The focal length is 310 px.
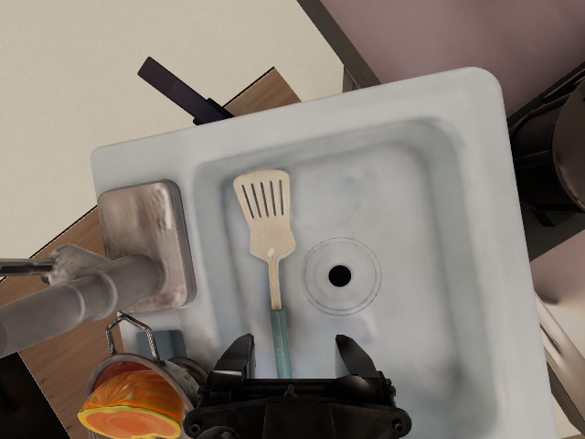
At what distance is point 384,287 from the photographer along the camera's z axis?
25.1cm

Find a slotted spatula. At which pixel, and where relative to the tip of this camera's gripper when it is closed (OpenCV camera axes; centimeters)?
(262, 231), offset (-2.7, -7.7, 5.4)

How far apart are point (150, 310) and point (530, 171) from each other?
0.287 meters

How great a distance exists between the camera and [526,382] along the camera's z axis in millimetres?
183

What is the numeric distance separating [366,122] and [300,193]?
0.282 feet

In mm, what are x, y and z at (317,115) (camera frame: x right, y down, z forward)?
(16, -65, 194)

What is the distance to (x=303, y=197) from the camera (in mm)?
257

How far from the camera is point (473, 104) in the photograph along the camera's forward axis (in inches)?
7.17

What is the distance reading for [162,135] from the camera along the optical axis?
20.9 cm

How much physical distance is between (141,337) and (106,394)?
47mm

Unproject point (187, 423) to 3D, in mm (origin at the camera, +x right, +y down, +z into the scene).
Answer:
(-47, 92, 140)

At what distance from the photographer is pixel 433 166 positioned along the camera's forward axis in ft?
0.736

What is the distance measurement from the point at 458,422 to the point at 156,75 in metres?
0.345

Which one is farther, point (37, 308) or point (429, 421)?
point (429, 421)

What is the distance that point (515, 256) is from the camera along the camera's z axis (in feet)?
0.596

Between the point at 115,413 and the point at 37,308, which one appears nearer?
the point at 37,308

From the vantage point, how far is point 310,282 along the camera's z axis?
26.1 centimetres
